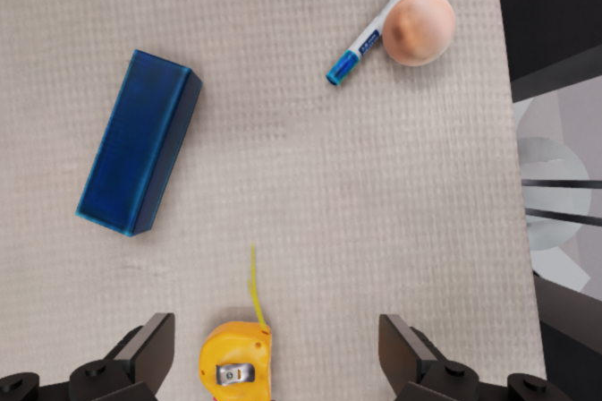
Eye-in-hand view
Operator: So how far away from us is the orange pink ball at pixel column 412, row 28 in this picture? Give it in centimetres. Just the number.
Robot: 26.9
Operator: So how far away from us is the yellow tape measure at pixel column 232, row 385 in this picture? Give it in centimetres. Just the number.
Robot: 28.7
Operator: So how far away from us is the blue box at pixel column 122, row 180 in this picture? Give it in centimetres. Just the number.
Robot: 28.0
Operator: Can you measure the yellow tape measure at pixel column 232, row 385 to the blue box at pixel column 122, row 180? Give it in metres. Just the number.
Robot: 0.205
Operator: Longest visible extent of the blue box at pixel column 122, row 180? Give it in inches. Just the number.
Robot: 6.1
